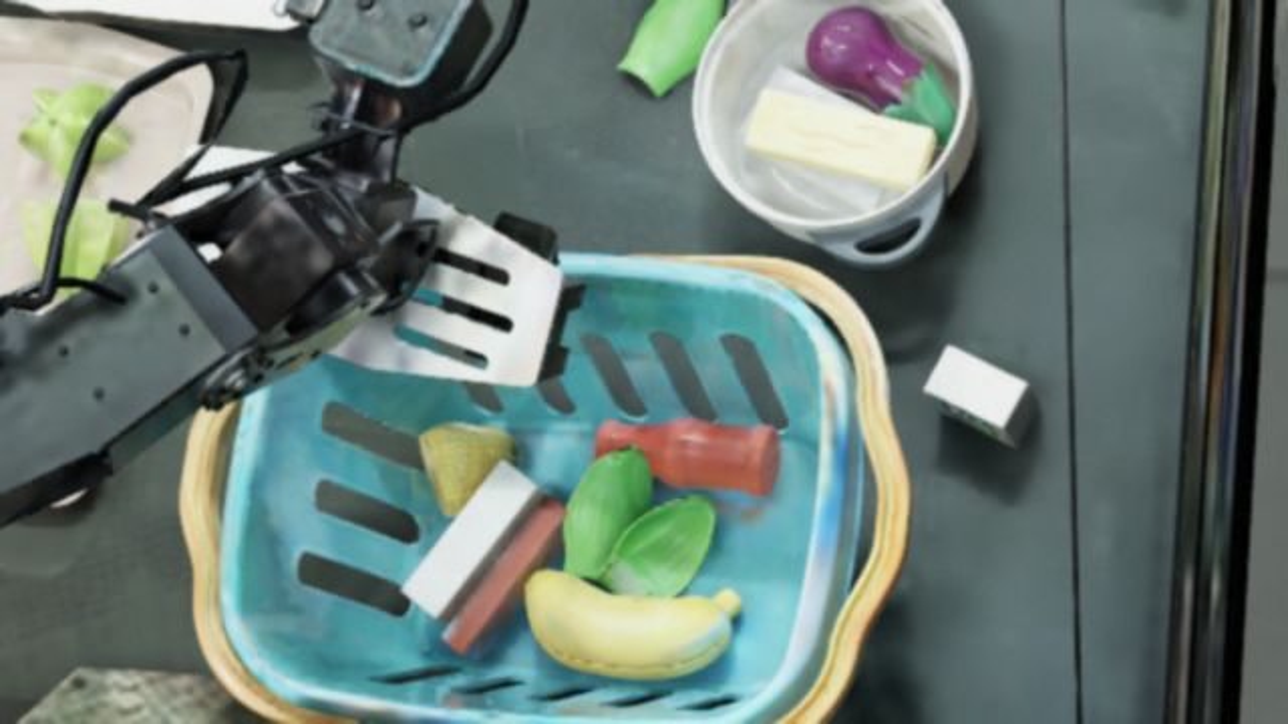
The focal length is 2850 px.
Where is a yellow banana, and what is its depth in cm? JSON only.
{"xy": [600, 630], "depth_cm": 115.7}
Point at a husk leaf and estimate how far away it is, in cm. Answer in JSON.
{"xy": [638, 564], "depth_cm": 118.8}
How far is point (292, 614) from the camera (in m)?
1.137
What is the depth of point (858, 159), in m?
1.177
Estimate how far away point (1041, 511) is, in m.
1.156
